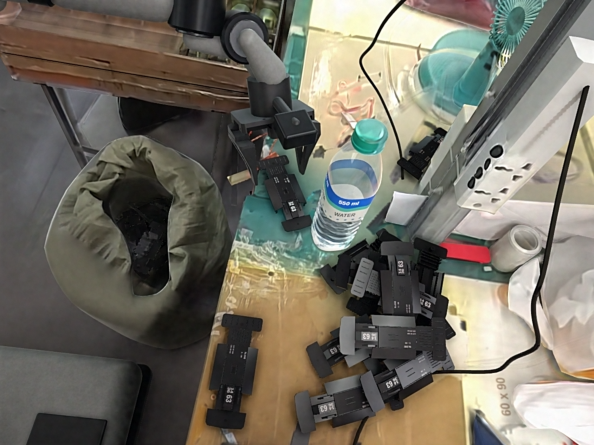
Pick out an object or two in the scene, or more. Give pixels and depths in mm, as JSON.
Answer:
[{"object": "whitish hollow cylinder", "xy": [506, 251], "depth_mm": 598}, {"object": "grey green sack", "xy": [163, 228], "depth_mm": 1058}, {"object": "flat black component", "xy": [232, 371], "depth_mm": 502}, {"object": "black plastic component", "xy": [310, 410], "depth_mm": 491}, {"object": "clear water bottle", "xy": [360, 185], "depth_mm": 470}]

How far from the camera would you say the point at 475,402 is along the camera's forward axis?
0.533 meters

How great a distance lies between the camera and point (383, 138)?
42.9 centimetres

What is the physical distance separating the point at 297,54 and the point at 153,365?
2.972 feet

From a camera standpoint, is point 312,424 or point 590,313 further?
point 590,313

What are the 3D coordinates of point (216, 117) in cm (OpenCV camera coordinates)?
(-27.8, -36.4, 151.2)

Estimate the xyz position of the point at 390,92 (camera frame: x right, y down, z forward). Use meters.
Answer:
(0.170, -0.236, 0.789)

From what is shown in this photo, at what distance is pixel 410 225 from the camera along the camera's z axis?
63.9 cm

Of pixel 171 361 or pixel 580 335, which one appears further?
pixel 171 361

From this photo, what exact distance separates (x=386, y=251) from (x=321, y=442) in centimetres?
23.6

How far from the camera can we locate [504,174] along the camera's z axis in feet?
1.432

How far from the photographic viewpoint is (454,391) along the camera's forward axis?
53.6 cm

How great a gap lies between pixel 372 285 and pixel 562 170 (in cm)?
25.7

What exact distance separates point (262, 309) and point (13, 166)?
1.322 metres

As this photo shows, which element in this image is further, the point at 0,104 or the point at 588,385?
the point at 0,104

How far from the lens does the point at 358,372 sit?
533mm

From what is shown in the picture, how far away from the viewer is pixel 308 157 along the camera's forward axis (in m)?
0.621

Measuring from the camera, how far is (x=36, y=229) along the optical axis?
1.362 m
